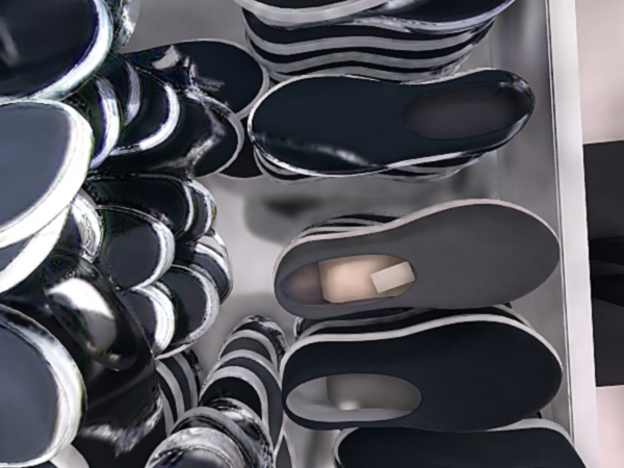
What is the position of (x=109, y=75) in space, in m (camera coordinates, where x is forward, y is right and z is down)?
(0.342, -0.173, -0.135)

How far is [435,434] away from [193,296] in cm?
29.1

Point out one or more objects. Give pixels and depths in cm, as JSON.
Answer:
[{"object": "slipper", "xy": [307, 127], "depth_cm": 34.4}]

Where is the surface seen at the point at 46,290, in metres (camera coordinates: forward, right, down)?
(0.316, -0.210, 0.045)

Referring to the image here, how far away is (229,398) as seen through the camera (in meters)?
0.374

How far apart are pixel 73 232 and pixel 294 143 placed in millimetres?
195

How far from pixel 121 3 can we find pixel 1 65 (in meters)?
0.113

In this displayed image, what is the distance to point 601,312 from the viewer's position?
1.008m

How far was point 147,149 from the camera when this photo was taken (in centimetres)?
42.4

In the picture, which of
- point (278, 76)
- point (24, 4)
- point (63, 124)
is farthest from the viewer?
point (278, 76)

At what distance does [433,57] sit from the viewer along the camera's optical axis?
418 mm

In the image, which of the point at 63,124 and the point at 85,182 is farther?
the point at 85,182

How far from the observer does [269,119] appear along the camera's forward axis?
1.144 ft

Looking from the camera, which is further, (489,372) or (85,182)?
(85,182)

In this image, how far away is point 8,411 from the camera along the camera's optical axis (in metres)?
0.241

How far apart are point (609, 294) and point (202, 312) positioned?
953 millimetres

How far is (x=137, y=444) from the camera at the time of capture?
351 mm

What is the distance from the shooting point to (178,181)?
1.498 ft
